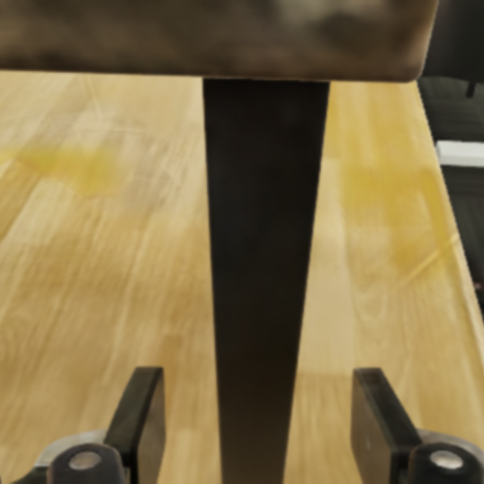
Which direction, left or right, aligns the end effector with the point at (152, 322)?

left

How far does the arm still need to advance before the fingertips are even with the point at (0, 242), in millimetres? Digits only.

184

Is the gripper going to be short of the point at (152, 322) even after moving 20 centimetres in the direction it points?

No.

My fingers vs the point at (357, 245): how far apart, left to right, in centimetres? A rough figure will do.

right 6

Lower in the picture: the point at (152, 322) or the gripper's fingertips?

The gripper's fingertips.

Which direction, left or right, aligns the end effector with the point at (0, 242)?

left

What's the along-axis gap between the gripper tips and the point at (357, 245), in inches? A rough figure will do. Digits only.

7

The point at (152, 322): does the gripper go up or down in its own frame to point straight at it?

down

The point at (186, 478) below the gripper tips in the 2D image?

Yes.

